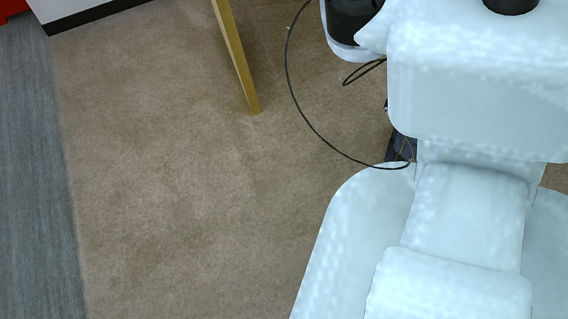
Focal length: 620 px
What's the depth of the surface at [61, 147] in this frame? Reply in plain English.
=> The estimated depth of the surface at [61, 147] from the camera is 1.85 m.
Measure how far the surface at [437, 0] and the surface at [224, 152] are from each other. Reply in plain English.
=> The actual distance between the surface at [437, 0] and the surface at [224, 152] is close to 1.02 m.
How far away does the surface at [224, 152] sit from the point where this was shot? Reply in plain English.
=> The surface at [224, 152] lies at roughly 1.74 m from the camera.
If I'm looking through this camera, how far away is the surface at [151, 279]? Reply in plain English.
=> The surface at [151, 279] appears at a camera distance of 1.56 m.
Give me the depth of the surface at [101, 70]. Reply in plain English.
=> Relative to the camera, the surface at [101, 70] sits at a depth of 2.00 m.
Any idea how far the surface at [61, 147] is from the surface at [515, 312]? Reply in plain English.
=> The distance of the surface at [61, 147] from the surface at [515, 312] is about 1.48 m.
